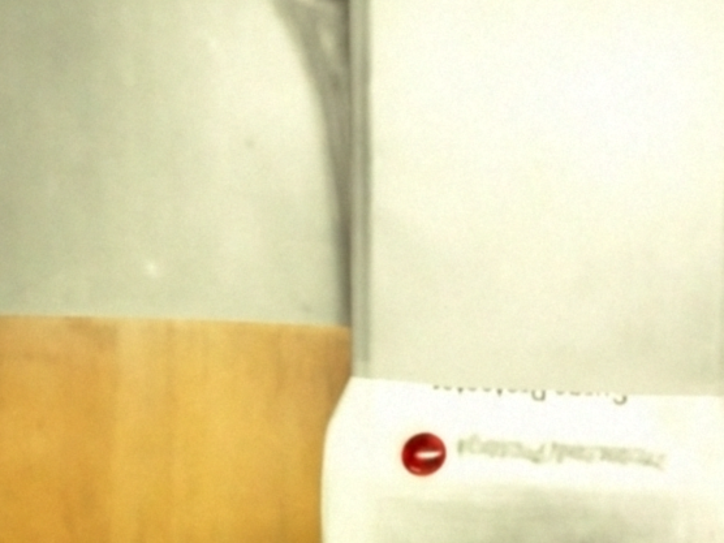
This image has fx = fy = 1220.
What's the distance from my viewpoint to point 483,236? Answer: 13.5 cm
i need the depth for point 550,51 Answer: 13.0 cm
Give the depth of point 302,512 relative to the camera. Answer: 17.5 cm
